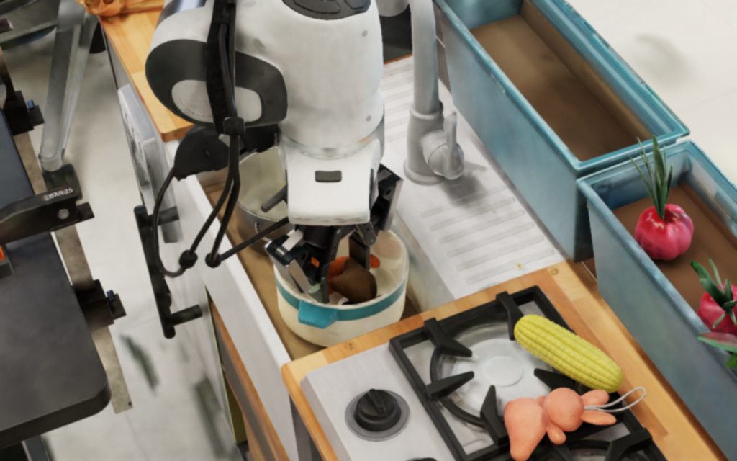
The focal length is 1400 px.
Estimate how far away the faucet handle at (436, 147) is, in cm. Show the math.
Actual size ≈ 3.3 cm
Endpoints: (423, 150), (459, 144)
Apparent size = √((459 - 423)² + (150 - 144)²) = 36 px
Distance from the camera = focal length · actual size / apparent size = 1400 · 3.3 / 36 = 128.3 cm
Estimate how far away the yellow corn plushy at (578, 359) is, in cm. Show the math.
Actual size ≈ 9.3 cm
Endpoints: (517, 322), (621, 385)
Apparent size = √((621 - 517)² + (385 - 322)²) = 122 px
Distance from the camera = focal length · actual size / apparent size = 1400 · 9.3 / 122 = 106.7 cm
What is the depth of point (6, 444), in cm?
94.3
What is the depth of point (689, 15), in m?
2.41
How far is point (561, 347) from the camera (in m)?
1.07
